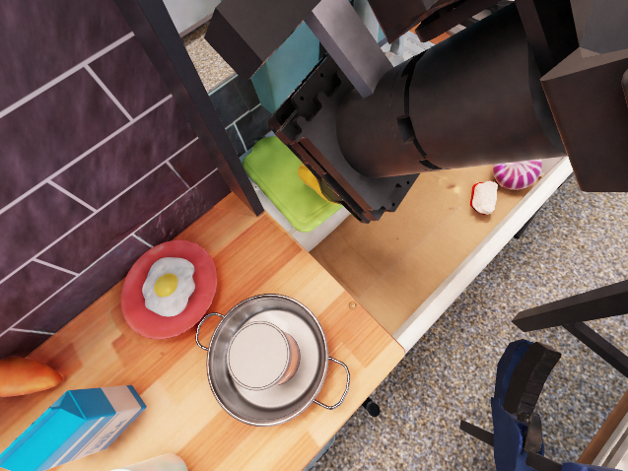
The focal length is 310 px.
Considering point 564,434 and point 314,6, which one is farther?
point 564,434

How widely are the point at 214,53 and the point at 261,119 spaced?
3.661 feet

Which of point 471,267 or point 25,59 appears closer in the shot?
point 25,59

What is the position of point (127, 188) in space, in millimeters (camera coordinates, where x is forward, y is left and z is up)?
(250, 152, 38)

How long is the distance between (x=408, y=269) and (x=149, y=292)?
299mm

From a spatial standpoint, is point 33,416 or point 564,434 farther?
point 564,434

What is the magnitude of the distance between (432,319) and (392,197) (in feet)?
0.465

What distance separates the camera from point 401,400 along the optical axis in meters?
0.728

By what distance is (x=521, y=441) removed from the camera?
277 mm

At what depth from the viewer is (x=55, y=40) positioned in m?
0.158

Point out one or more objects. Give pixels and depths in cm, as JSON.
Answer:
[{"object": "silver metal pot", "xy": [273, 401], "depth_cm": 26.6}, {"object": "orange carrot", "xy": [18, 378], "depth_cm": 26.8}, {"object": "red plate", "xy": [187, 317], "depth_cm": 29.0}]

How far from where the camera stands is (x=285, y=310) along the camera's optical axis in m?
0.293

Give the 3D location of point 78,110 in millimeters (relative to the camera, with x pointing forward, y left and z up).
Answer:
(187, 145, 77)

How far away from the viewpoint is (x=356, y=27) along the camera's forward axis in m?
0.147

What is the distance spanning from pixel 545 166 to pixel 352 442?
2.148ft

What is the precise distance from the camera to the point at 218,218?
13.37 inches

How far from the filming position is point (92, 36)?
0.549ft

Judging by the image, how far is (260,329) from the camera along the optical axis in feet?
0.738
